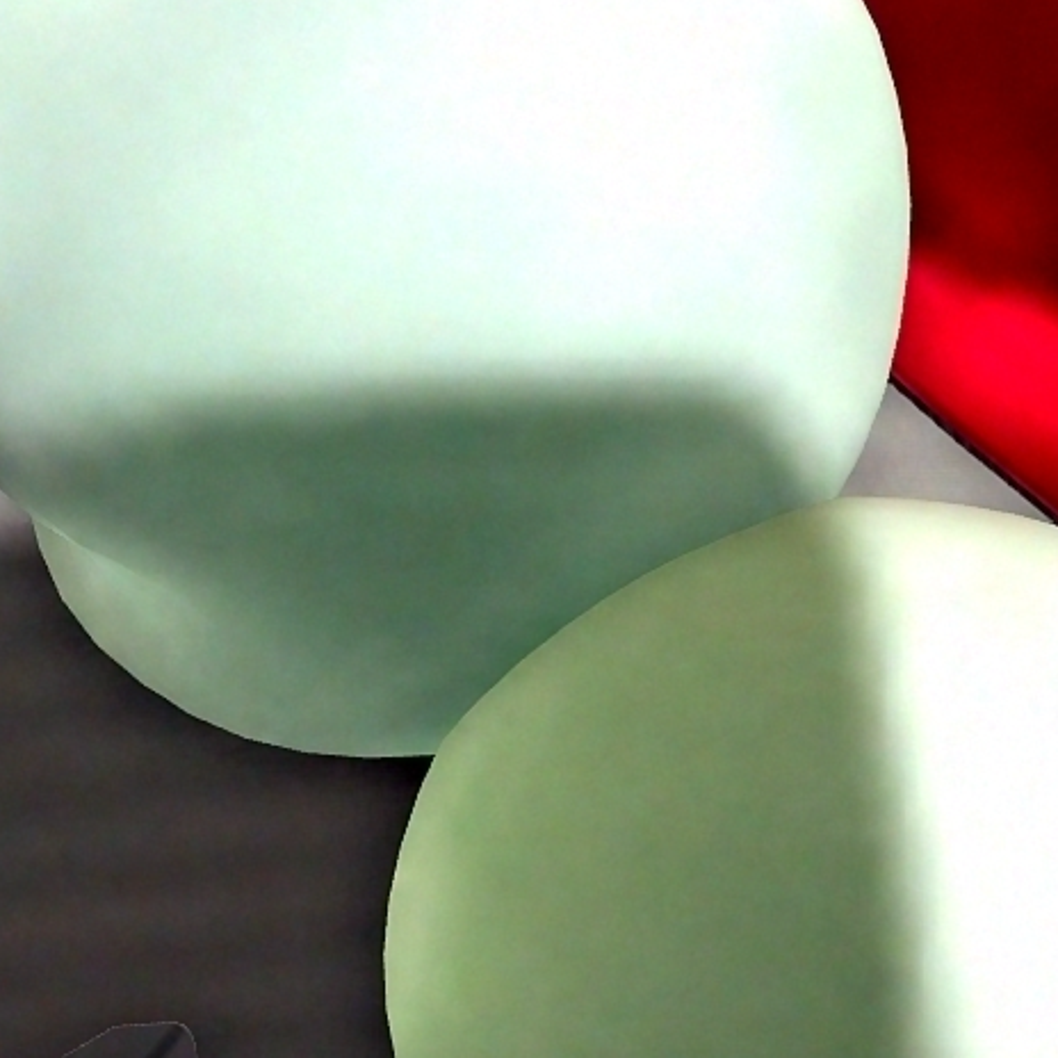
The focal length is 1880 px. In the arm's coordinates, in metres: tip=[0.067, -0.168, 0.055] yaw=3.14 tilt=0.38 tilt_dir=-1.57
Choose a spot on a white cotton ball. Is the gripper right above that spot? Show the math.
White cotton ball: pixel (359, 60)
Spot straight below the gripper: (799, 1012)
Error right in the image ≈ -0.025 m
Error up in the image ≈ 0.061 m
Image right, in the arm's axes = (cos(yaw), sin(yaw)) = (cos(3.14), sin(3.14)) = (-1.000, 0.002)
Image up, in the arm's axes = (-sin(yaw), cos(yaw)) = (-0.002, -1.000)
Move = error right × image right + error up × image up = -0.025 × (-1.000, 0.002) + 0.061 × (-0.002, -1.000) = (0.025, -0.061) m
New position = tip + move = (0.067, -0.168) + (0.025, -0.061) = (0.092, -0.229) m
Distance to move = √(0.025² + (-0.061)²) = 0.066 m
Lined up (within 0.02 m)? 0.066 ≥ 0.02, so no
